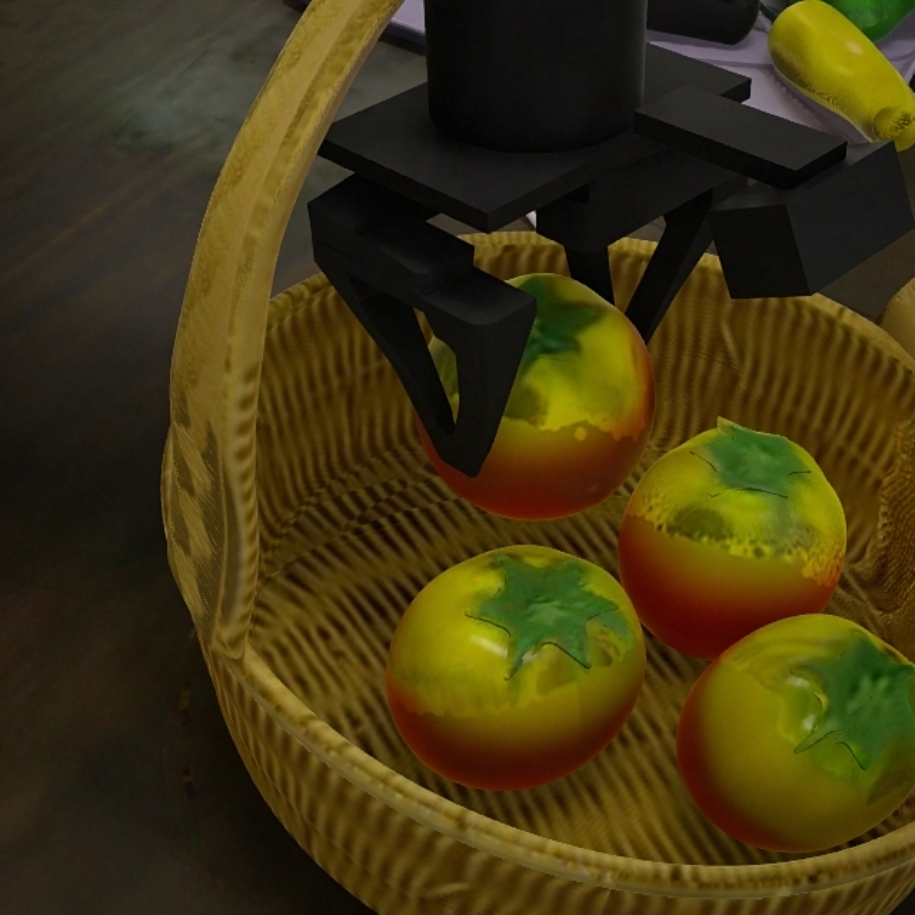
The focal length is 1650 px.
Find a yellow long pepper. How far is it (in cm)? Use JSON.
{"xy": [847, 73], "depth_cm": 74.4}
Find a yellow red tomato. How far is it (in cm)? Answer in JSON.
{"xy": [794, 722], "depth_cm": 43.4}
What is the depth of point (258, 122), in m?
0.32
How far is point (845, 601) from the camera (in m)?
0.55
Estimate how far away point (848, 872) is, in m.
0.38
